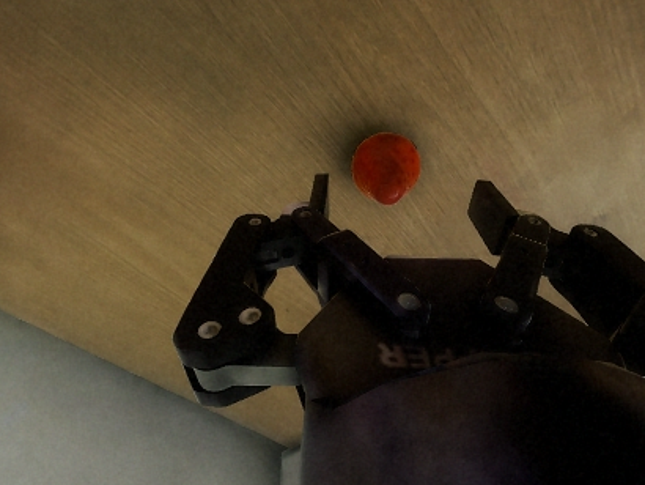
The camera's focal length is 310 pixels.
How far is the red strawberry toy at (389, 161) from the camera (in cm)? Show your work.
True size: about 4.2 cm
Edges: (360, 191), (410, 141)
Size in the image = sqrt((410 - 360)^2 + (191 - 141)^2) = 71 px
Distance from the camera = focal length * true size / size in the image = 310 * 4.2 / 71 = 18.3 cm
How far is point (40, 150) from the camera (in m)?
0.207
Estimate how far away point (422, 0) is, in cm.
16.4
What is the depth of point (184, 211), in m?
0.233
